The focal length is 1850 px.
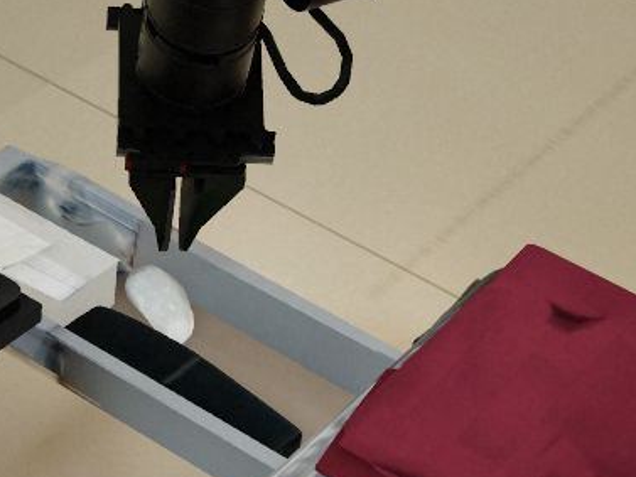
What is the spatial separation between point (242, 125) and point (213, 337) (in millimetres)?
198

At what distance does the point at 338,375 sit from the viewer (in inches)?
42.50

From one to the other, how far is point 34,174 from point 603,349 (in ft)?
1.276

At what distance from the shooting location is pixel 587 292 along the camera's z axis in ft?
3.299

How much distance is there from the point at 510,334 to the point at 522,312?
0.062 ft

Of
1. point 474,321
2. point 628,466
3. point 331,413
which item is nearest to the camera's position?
point 628,466

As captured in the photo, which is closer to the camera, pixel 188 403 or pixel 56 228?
pixel 188 403

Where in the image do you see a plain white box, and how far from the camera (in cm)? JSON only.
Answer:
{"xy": [19, 240], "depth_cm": 108.5}

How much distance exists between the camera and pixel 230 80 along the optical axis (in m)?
0.924

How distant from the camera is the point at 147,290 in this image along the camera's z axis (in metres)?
1.115

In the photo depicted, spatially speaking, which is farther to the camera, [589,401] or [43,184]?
[43,184]

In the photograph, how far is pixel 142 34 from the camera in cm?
92.1

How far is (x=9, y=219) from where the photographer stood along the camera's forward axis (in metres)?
1.101

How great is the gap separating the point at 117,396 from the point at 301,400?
10.8 centimetres

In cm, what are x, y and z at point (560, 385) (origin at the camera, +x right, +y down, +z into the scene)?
(12.5, 7.6, 95.1)

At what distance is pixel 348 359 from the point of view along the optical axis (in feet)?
3.505

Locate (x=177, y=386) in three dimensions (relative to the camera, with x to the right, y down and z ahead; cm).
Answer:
(-7.8, 8.3, 103.6)

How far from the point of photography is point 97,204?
113.7 centimetres
